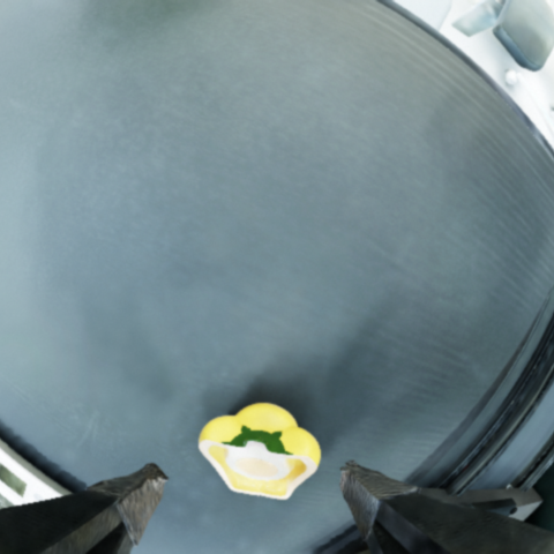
Along the gripper's pointing direction, how far is the fingertip plane from pixel (504, 461) (inches)? Digits only. Answer: 1.9
If the end effector wanted to touch pixel (392, 207), how should it shift along each of its own axes (inches)? Answer: right by 2.1, up by 3.9, forward by 1.0
do i go right to grab pixel (504, 461)? True or false? Answer: True.
Tell me the gap between the fingertips and pixel (73, 390). [inches] Digits only. Answer: 4.0
